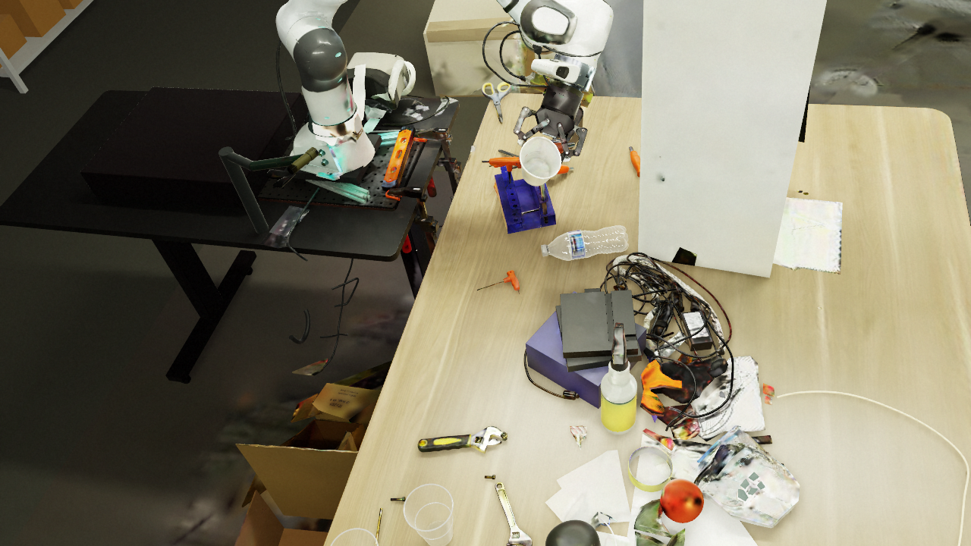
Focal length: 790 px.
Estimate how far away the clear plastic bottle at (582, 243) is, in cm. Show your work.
True span ≈ 18.9 cm
Edge pixels: (547, 249), (627, 236)
Span in pixels = √((627 - 547)² + (249 - 236)²) = 81 px
Depth = focal length · true span / span in pixels = 790 · 18.9 / 81 = 184.3 cm
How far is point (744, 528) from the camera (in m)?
1.398
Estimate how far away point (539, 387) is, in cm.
164.8
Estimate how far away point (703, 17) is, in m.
1.364
